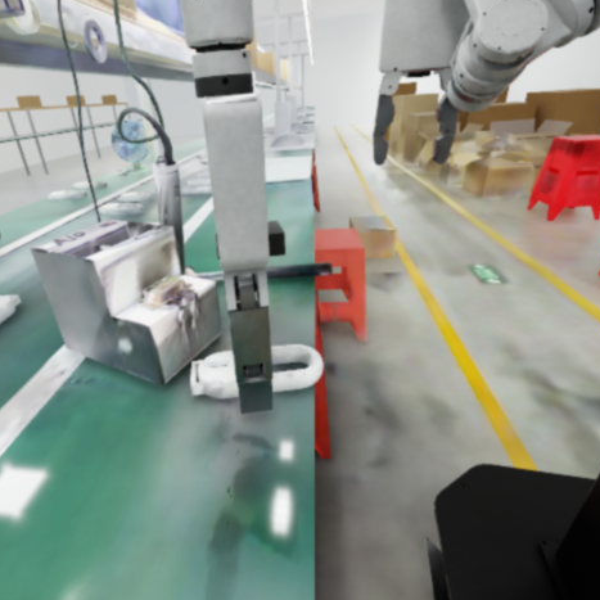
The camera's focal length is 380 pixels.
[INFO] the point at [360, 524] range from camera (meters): 1.069
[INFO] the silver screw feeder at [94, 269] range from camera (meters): 0.383
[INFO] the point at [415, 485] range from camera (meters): 1.192
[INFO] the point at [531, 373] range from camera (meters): 1.680
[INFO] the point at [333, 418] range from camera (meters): 1.416
